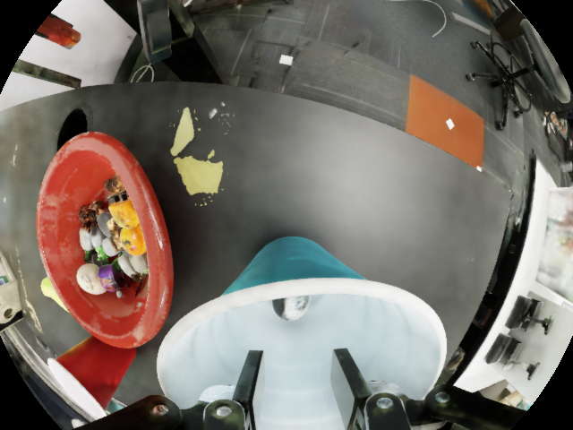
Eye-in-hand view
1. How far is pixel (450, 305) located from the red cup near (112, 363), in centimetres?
35.8
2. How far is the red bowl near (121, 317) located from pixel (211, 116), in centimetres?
18.5
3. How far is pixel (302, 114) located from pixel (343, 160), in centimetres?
4.7
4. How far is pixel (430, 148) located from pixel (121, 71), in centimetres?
136.5
